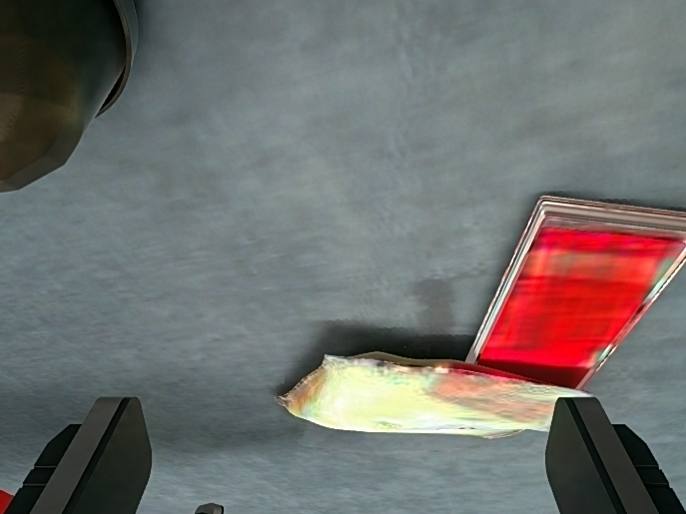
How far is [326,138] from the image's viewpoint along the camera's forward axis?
0.236 meters

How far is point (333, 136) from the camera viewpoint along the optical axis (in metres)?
0.235

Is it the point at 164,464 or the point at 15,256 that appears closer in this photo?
the point at 15,256

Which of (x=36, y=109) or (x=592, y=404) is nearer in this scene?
(x=592, y=404)

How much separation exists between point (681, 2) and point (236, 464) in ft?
1.497

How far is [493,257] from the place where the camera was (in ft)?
0.939

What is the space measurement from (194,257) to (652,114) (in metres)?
0.214

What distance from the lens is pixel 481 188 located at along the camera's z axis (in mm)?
252

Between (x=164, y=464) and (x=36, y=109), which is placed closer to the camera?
(x=36, y=109)

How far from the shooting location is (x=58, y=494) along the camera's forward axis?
0.095 metres

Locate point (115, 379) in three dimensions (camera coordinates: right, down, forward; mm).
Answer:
(-152, 82, 394)

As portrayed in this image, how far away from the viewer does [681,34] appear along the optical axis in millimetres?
196

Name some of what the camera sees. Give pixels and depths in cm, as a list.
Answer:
- red flat box (592,291): 28.1 cm
- wrapped food bag (446,395): 33.2 cm

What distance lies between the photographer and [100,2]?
177 millimetres

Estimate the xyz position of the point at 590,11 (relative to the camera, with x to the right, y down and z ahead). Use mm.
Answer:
(82, -81, 192)

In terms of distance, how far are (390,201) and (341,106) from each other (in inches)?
2.11

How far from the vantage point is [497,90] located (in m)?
0.216

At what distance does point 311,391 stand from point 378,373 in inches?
2.25
